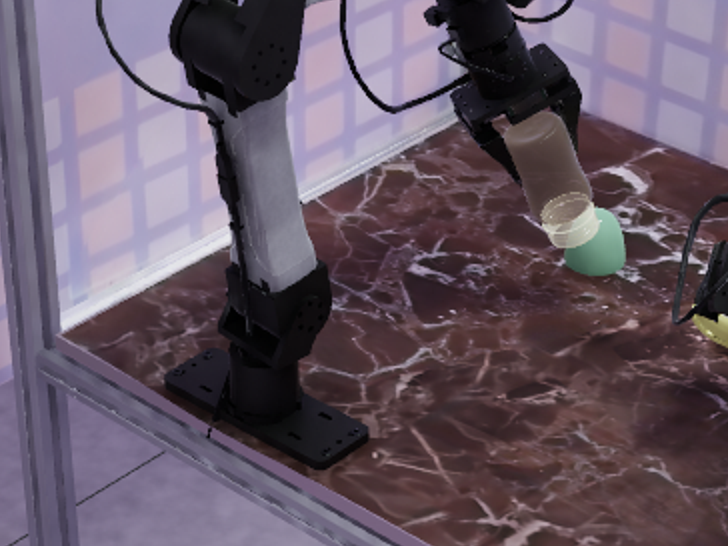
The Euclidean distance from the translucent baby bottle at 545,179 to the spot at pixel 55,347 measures 1.6 feet.
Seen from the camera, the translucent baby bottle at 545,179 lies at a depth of 7.0 feet.
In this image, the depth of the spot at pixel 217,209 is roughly 8.0 feet.
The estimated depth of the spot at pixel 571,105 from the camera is 6.9 feet.
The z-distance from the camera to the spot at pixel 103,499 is 10.5 feet.
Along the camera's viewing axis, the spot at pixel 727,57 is 7.9 feet out.
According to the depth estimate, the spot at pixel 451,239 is 7.7 feet from the camera.
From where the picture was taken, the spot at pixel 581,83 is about 8.4 feet away.
